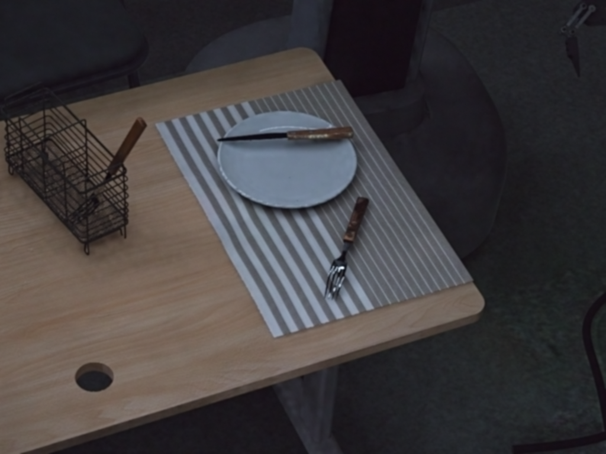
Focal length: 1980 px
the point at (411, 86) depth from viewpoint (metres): 3.45
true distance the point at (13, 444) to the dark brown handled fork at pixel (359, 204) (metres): 0.63
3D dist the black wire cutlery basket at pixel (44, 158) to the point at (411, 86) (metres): 0.93
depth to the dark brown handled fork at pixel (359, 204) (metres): 2.85
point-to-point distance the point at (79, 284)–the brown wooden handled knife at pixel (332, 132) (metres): 0.46
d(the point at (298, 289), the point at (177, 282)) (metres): 0.17
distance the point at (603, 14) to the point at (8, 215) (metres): 0.92
